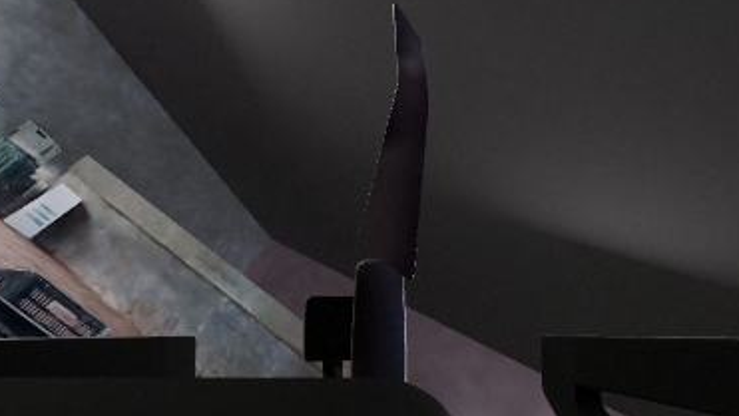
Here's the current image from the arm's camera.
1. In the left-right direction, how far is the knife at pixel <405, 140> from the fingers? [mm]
Right: 19 millimetres
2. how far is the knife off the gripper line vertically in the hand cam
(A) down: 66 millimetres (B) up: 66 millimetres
(B) up: 66 millimetres
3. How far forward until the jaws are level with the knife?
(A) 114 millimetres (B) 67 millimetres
(B) 67 millimetres
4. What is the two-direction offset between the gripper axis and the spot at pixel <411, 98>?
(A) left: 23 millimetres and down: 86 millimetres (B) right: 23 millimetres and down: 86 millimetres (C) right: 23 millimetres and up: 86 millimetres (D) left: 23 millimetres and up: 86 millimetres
(C) right: 23 millimetres and up: 86 millimetres
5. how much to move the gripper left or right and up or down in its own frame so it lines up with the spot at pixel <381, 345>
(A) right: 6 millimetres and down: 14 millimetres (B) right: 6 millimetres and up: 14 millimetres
(A) right: 6 millimetres and down: 14 millimetres
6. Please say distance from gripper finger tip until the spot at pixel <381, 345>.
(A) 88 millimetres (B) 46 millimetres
(B) 46 millimetres
